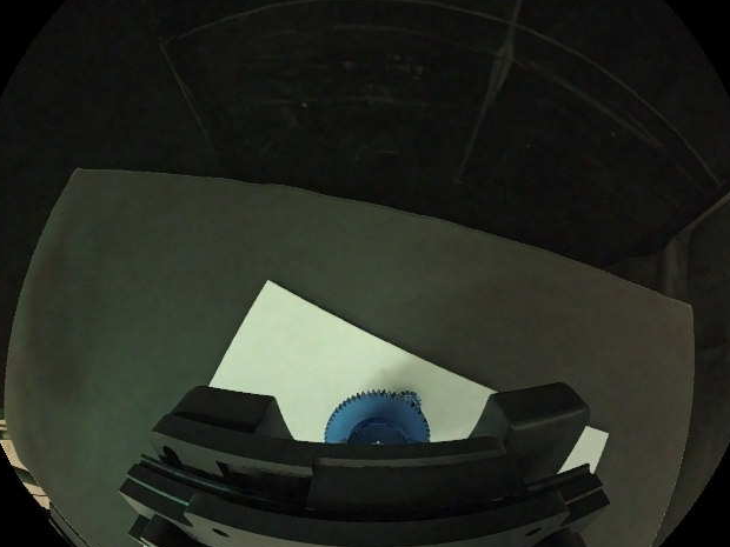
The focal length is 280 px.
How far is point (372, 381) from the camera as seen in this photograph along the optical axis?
0.685ft

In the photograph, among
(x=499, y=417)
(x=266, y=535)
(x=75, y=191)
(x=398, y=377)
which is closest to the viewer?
(x=266, y=535)

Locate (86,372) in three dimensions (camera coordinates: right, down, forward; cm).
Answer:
(-35.0, 12.6, 20.7)

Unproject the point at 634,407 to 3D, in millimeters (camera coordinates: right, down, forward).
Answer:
(313, 157, 187)

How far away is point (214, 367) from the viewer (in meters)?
0.219

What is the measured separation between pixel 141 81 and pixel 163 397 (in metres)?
0.864

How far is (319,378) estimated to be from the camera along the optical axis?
0.689 ft

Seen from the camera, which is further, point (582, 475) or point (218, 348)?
point (218, 348)

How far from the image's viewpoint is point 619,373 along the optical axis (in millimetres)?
203

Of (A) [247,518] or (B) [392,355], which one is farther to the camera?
(B) [392,355]

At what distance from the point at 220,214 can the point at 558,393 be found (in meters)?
0.309

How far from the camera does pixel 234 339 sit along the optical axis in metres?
0.220

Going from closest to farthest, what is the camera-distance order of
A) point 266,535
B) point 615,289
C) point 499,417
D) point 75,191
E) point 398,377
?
1. point 266,535
2. point 499,417
3. point 398,377
4. point 615,289
5. point 75,191

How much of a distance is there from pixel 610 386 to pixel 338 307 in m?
0.305

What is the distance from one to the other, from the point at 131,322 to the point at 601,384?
515 millimetres

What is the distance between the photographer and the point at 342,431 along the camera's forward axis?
0.468ft

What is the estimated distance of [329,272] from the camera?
0.813ft

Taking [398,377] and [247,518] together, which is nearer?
[247,518]

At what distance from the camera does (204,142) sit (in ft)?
2.720

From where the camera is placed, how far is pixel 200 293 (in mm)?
243

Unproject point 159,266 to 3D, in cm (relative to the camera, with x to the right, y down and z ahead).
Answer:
(-23.1, -0.7, 25.3)

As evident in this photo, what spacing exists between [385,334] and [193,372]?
0.603ft
